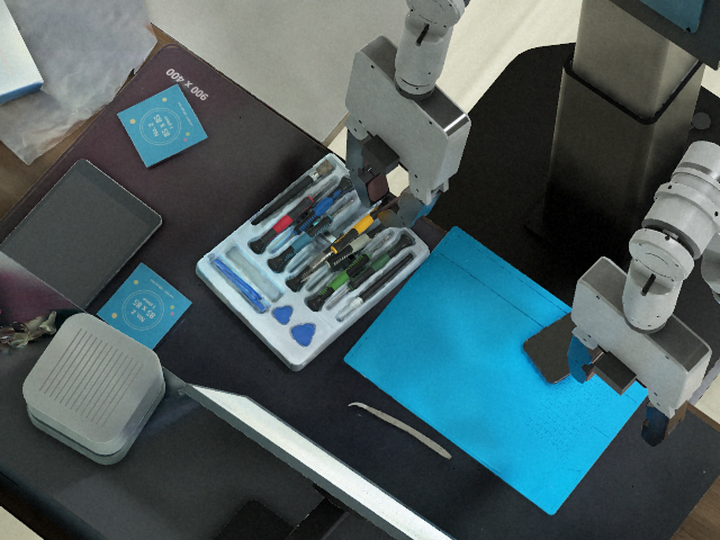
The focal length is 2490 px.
Camera distance of the blue work mat located at <443, 308>? Roughly 10.1ft
Compute the depth of the computer monitor located at <304, 457> in camera coordinates. Roughly 9.1ft
How far from the camera would you say point <295, 305> is? Roughly 10.1ft
13ft: is the small computer located at <92, 358> farther than that from the camera? Reply YES or NO. NO
What's the distance between the white tool tray located at <286, 349> and the computer monitor located at <304, 457>? Roughly 1.0ft
How far is the small computer located at <92, 358> located from point <406, 264>? Roughly 1.6ft
How far into the scene is the white tool tray located at <286, 349>, counting from the camera? Roughly 10.0ft
